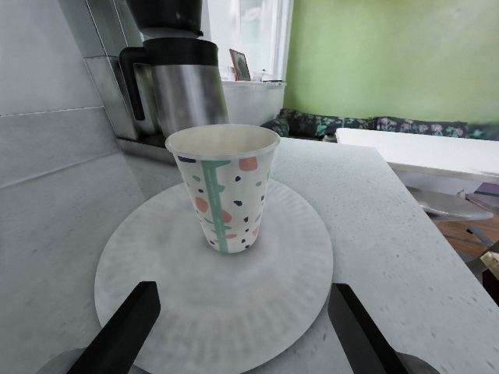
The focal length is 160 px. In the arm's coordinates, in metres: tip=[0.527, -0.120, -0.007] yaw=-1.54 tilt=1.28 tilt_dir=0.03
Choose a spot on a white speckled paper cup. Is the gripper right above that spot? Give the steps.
White speckled paper cup: pixel (219, 199)
Going straight down, the gripper lands at: (243, 307)
Error right in the picture ≈ -0.018 m
Error up in the picture ≈ 0.040 m
Picture right, in the arm's axes = (cos(yaw), sin(yaw)) = (cos(-1.54), sin(-1.54)) = (0.031, -1.000)
Picture up, in the arm's axes = (-sin(yaw), cos(yaw)) = (1.000, 0.031)
Move = error right × picture right + error up × picture up = -0.018 × (0.031, -1.000) + 0.040 × (1.000, 0.031) = (0.039, 0.019) m
Target = tip + move = (0.527, -0.120) + (0.039, 0.019) = (0.566, -0.101) m
Distance to move = √(0.039² + 0.019²) = 0.043 m
Lined up (within 0.02 m)? 0.043 ≥ 0.02, so no
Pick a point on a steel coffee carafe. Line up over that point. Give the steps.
Steel coffee carafe: pixel (194, 104)
Going straight down, the gripper lands at: (243, 307)
Error right in the picture ≈ -0.097 m
Error up in the picture ≈ 0.279 m
Picture right, in the arm's axes = (cos(yaw), sin(yaw)) = (cos(-1.54), sin(-1.54)) = (0.031, -1.000)
Picture up, in the arm's axes = (-sin(yaw), cos(yaw)) = (1.000, 0.031)
Move = error right × picture right + error up × picture up = -0.097 × (0.031, -1.000) + 0.279 × (1.000, 0.031) = (0.276, 0.106) m
Target = tip + move = (0.527, -0.120) + (0.276, 0.106) = (0.803, -0.014) m
Distance to move = √(0.276² + 0.106²) = 0.296 m
Lined up already (within 0.02 m)? 0.296 ≥ 0.02, so no
